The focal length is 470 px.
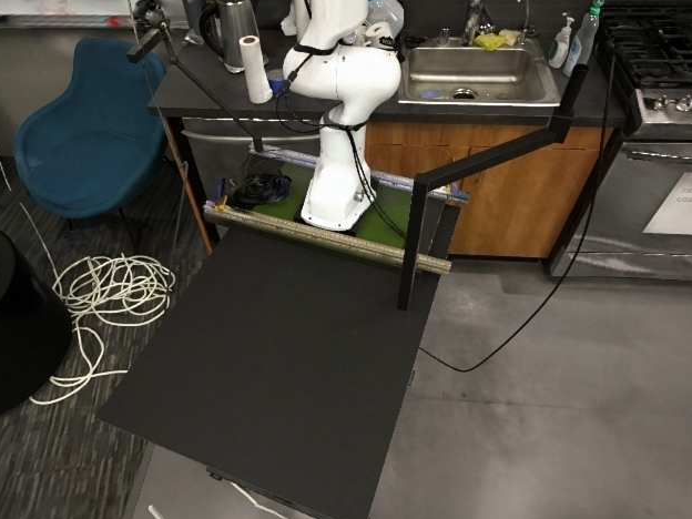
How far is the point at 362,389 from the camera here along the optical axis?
95.8 centimetres

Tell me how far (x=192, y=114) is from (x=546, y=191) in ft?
4.46

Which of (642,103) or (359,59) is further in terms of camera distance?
(642,103)

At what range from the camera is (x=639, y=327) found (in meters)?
2.05

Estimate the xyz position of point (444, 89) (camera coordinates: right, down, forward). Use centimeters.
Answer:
(39.7, -69.1, 192.8)

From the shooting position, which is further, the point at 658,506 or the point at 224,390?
the point at 658,506

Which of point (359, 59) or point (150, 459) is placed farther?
point (150, 459)

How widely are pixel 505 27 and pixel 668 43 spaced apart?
58.2 cm

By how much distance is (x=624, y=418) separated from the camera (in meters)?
1.79

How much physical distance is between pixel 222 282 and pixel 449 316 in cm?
123.6

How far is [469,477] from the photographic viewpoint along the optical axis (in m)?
1.66

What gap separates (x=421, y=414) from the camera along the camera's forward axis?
5.926ft

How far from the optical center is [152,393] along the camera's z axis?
954mm

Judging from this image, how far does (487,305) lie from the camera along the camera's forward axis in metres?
2.13

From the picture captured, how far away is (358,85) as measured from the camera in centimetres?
98.5

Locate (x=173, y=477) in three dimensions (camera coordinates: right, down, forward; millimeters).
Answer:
(-622, 787, 1657)

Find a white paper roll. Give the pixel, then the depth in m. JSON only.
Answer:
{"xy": [248, 50], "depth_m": 1.499}

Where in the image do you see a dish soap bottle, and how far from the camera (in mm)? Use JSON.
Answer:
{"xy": [583, 47], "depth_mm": 1625}

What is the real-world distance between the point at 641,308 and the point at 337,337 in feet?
5.60
